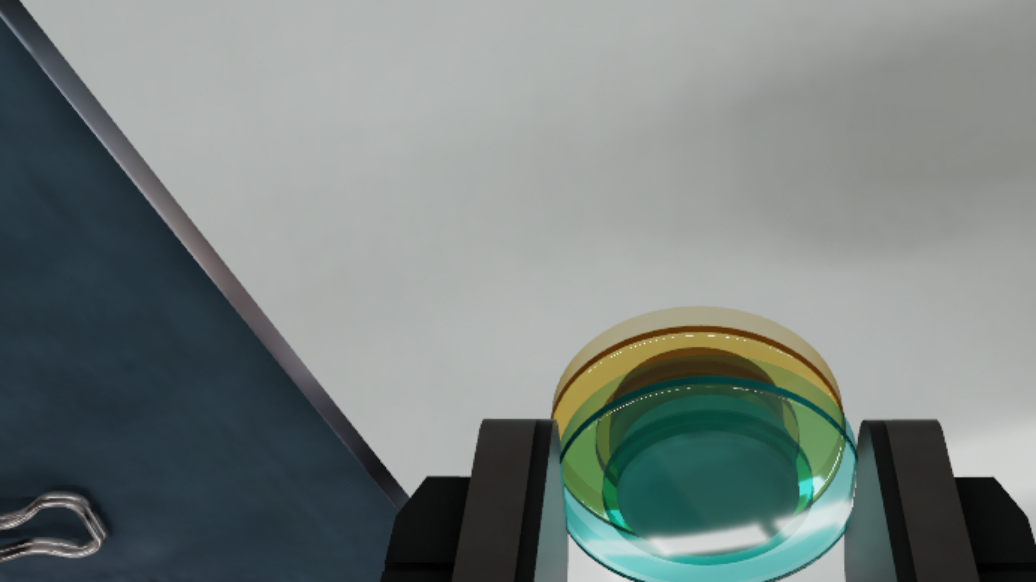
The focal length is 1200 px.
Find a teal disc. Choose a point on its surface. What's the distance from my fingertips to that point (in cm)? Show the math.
Where the fingertips would meet: pixel (709, 532), depth ~ 11.4 cm
Teal disc: pixel (707, 485), depth ~ 11.6 cm
Forward = object depth - fingertip depth = 11.6 - 11.4 = 0.2 cm
Right of the fingertips ~ 0.0 cm
Down from the fingertips ~ -0.4 cm
Distance = sqrt(forward**2 + right**2 + down**2) = sqrt(0.2**2 + 0.0**2 + (-0.4)**2) = 0.4 cm
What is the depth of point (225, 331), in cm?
18.4
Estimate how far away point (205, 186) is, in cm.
15.8
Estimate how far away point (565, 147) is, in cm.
15.4
